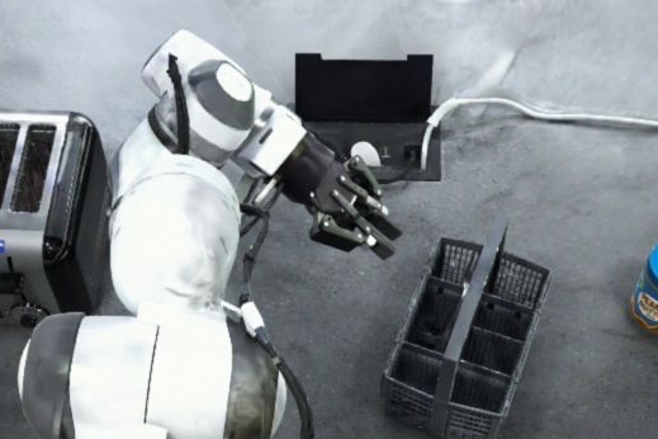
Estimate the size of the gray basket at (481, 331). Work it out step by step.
Real size ≈ 28.9 cm
Edges: (430, 436), (505, 215)
Size in pixels = √((505 - 430)² + (436 - 215)²) = 233 px
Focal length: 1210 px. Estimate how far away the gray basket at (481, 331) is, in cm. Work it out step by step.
Distance from the camera = focal length × real size / size in pixels = 1210 × 28.9 / 233 = 150.1 cm
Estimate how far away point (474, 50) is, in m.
1.85
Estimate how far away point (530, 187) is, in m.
1.72
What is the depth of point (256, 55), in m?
1.86
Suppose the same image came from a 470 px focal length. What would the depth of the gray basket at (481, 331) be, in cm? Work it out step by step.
Distance from the camera = focal length × real size / size in pixels = 470 × 28.9 / 233 = 58.3 cm
